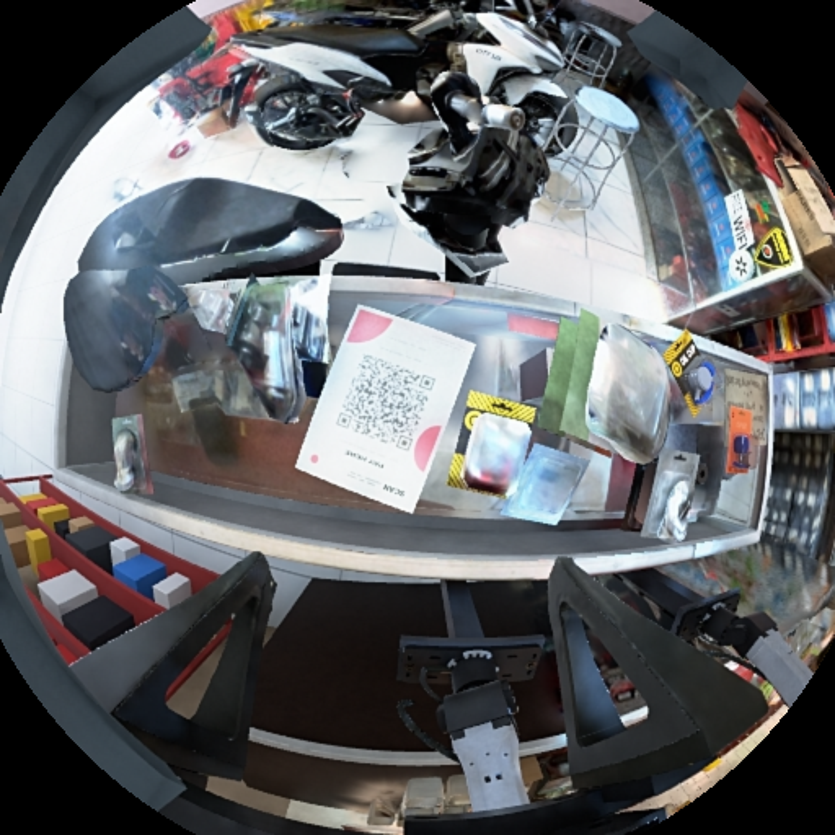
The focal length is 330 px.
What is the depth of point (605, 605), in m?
0.061
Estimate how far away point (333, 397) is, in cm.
38.8
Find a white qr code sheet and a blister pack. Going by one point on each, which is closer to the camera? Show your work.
White qr code sheet: pixel (395, 395), depth ~ 38.8 cm
Blister pack: pixel (604, 375), depth ~ 29.1 cm
Compare the depths: 29.1 < 38.8
Closer: blister pack
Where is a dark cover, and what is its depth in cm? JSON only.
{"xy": [105, 307], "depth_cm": 35.5}
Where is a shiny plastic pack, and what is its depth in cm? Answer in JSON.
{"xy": [271, 348], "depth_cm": 34.2}
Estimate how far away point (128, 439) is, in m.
0.366
